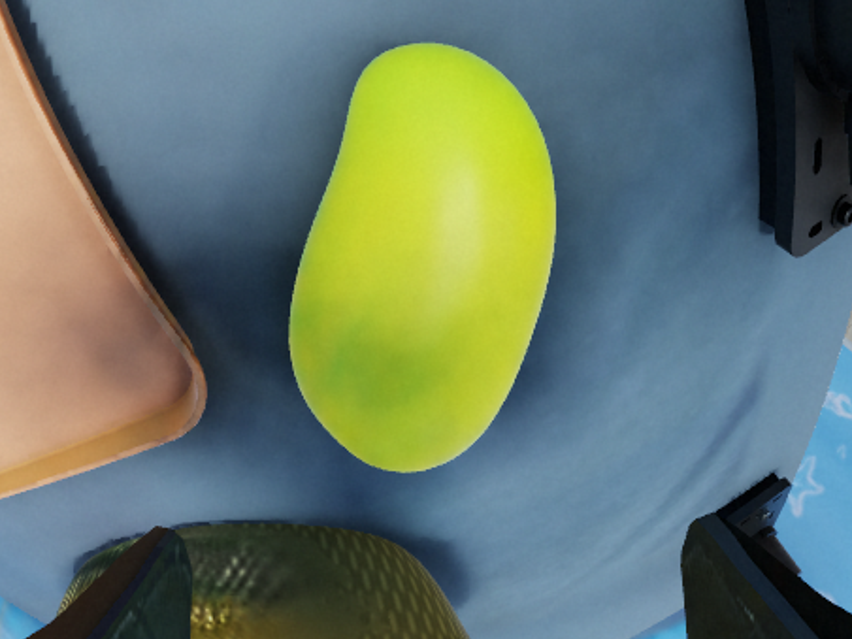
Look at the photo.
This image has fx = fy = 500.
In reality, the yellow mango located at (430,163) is 0.055 m wide.
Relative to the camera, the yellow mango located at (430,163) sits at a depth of 0.095 m.
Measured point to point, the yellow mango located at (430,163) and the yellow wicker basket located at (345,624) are 0.182 m apart.
